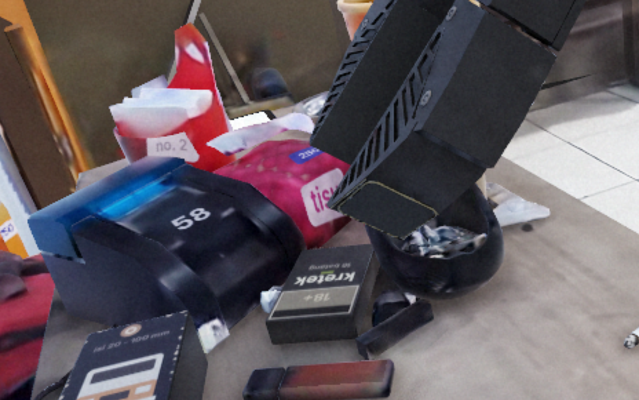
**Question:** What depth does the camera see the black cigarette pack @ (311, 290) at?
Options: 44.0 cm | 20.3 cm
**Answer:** 44.0 cm

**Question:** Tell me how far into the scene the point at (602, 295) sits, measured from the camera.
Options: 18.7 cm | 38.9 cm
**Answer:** 38.9 cm

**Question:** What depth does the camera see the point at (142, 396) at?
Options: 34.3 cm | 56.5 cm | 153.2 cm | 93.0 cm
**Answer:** 34.3 cm

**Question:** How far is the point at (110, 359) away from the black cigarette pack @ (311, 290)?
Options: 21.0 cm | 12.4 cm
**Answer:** 12.4 cm

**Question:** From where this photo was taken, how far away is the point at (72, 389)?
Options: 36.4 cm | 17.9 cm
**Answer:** 36.4 cm

